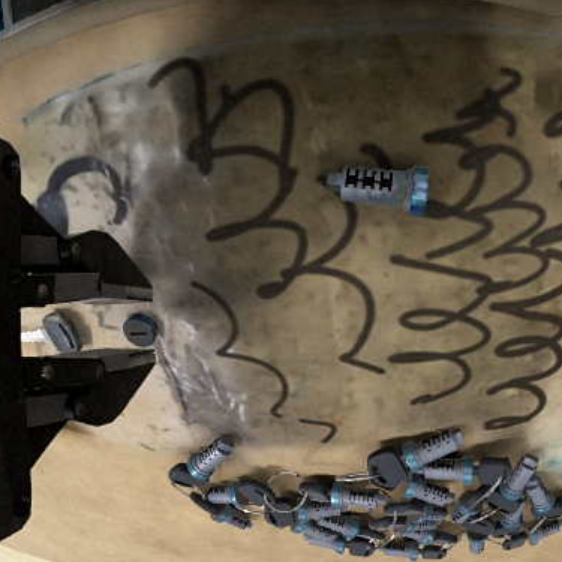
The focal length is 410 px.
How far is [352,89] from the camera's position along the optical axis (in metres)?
0.128

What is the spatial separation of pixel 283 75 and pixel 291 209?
0.050 metres

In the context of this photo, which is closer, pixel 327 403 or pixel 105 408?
pixel 105 408

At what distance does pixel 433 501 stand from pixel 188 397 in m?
0.157

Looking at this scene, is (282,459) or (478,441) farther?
(282,459)

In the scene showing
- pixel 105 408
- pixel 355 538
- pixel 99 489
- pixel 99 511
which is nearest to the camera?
pixel 105 408

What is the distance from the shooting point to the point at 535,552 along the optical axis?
0.886 feet

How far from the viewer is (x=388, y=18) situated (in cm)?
11.3

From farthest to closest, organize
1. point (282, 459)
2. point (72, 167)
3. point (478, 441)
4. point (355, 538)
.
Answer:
point (355, 538), point (282, 459), point (478, 441), point (72, 167)

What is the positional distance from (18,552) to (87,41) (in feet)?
2.521

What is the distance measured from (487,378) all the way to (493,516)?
0.502 ft

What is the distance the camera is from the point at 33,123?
14.7 centimetres

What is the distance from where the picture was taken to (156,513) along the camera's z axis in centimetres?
29.8

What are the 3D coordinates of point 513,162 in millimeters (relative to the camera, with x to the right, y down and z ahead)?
(82, -46, 129)

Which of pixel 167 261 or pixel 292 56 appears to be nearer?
pixel 292 56

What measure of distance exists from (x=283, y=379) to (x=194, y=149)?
0.115 meters

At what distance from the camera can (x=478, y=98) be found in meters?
0.121

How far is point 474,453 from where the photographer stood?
0.206 meters

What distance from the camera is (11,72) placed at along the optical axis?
0.444 ft

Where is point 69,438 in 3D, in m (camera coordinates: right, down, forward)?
(-0.158, 0.107, 0.258)

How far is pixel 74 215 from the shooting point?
0.546ft

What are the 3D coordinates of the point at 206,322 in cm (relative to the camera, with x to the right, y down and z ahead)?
(-3.4, 1.9, 18.6)

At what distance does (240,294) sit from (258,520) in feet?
0.671
